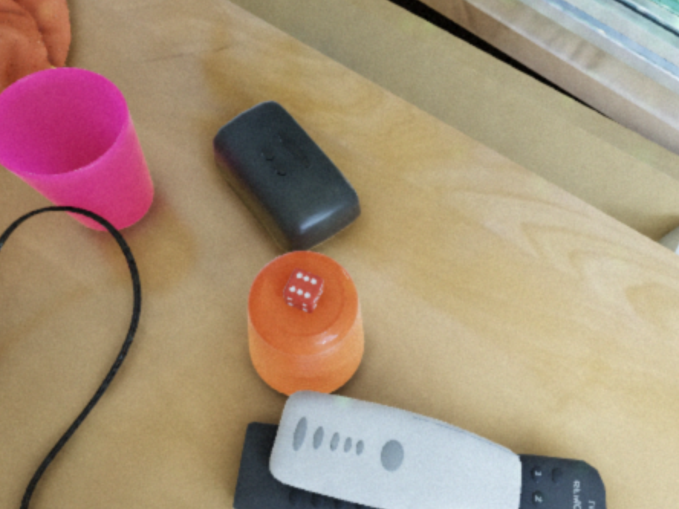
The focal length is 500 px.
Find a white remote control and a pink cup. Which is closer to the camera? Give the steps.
White remote control: pixel (314, 448), depth ≈ 25.4 cm
Pink cup: pixel (80, 161), depth ≈ 34.7 cm
Depths: 25.4 < 34.7
Answer: white remote control
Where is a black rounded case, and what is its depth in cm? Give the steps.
Location: (294, 167)
Endpoints: (235, 117), (332, 236)
Size in pixels = √((332 − 235)² + (236 − 117)²) = 154 px
Actual size ≈ 10.6 cm
Distance = focal length × actual size / size in pixels = 500 × 10.6 / 154 = 34.4 cm
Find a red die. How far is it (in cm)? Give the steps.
Location: (305, 298)
Endpoints: (295, 307), (311, 273)
Size in pixels = √((311 − 295)² + (307 − 273)²) = 38 px
Actual size ≈ 1.8 cm
Distance = focal length × actual size / size in pixels = 500 × 1.8 / 38 = 23.7 cm
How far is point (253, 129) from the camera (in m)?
0.34
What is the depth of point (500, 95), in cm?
49.4
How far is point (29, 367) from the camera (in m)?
0.31
